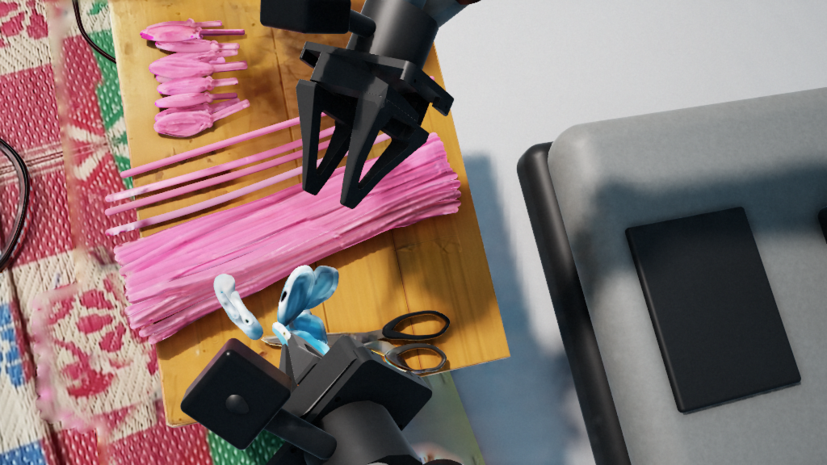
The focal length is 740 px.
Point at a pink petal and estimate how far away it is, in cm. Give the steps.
Pixel: (185, 99)
Endpoints: (155, 103), (237, 95)
Apparent span = √((237 - 155)² + (103 - 95)²) = 82 px
True span ≈ 7.2 cm
Depth = focal length · true span / apparent span = 740 · 7.2 / 82 = 65.0 cm
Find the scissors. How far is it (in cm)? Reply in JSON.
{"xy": [365, 337], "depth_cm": 64.0}
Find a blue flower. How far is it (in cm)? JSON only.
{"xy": [296, 314], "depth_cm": 53.7}
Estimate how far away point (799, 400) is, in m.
0.785
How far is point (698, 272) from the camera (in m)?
0.793
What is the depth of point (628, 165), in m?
0.818
